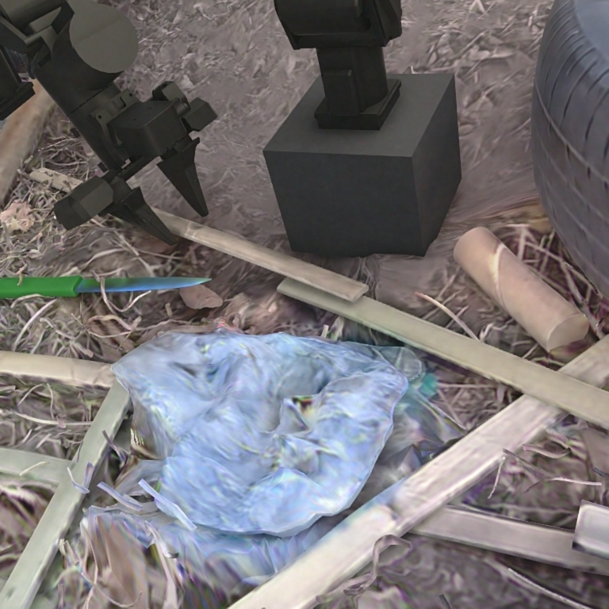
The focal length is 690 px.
Query: The small dry brown leaf at pixel (190, 296) closer than the short tube at pixel (541, 312)? (Y/N)
Result: N
Query: The flat beige strip at pixel (251, 249) closer than the long flat strip at pixel (496, 365)? (Y/N)
Result: N
Query: The spot at pixel (339, 197) closer than the light blue plastic bag at pixel (302, 416)? (Y/N)
Result: N
